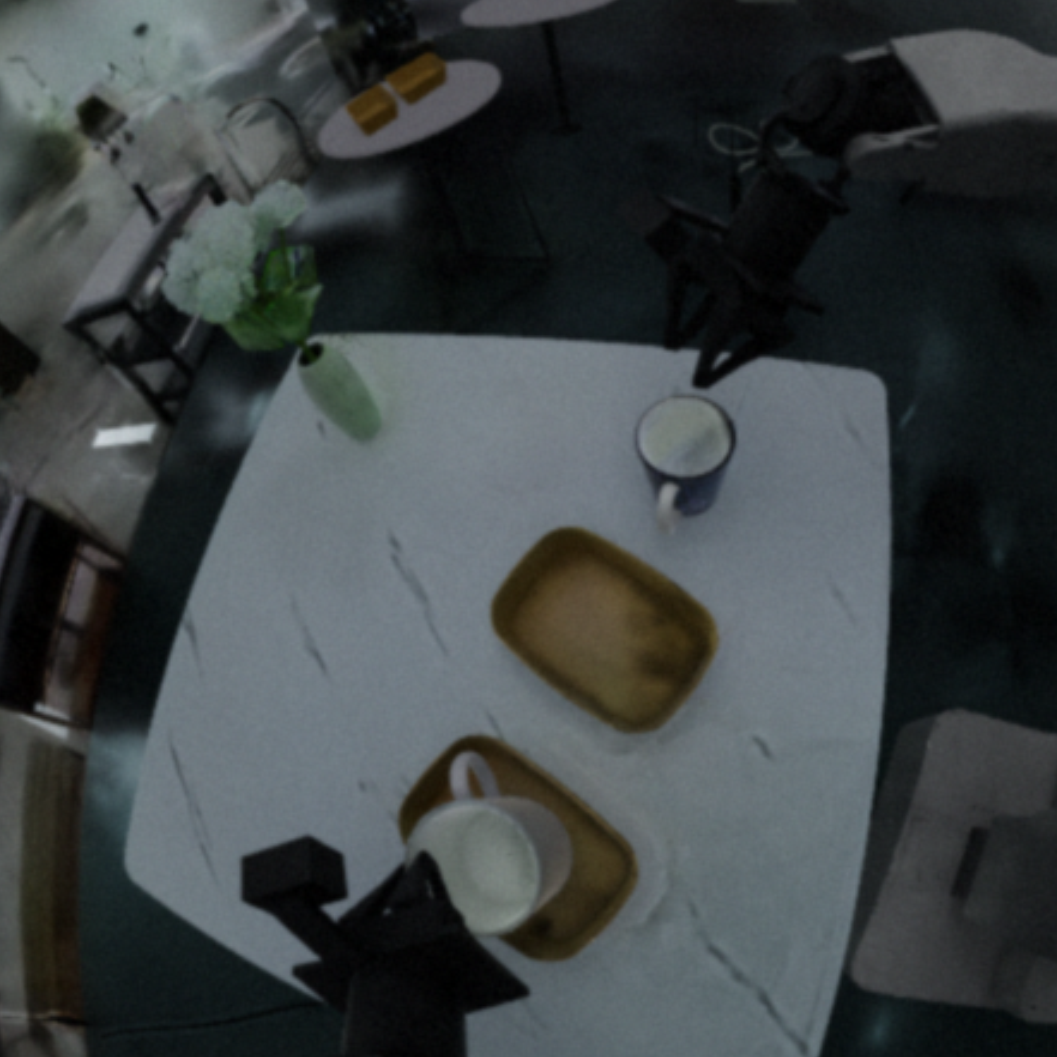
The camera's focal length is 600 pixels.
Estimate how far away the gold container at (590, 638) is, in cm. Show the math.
Real size ~ 17.5 cm
Opposite edges: (517, 563), (692, 694)
Size in the image = sqrt((692 - 517)**2 + (694 - 563)**2) = 219 px
Depth = focal length * real size / size in the image = 600 * 17.5 / 219 = 47.9 cm
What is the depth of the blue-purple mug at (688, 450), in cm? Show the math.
Real size ~ 9.9 cm
Opposite edges: (674, 395), (704, 510)
Size in the image = sqrt((704 - 674)**2 + (510 - 395)**2) = 119 px
Depth = focal length * real size / size in the image = 600 * 9.9 / 119 = 49.9 cm
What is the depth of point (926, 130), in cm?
27.6
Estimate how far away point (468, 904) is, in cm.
32.0
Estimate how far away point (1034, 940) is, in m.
0.441
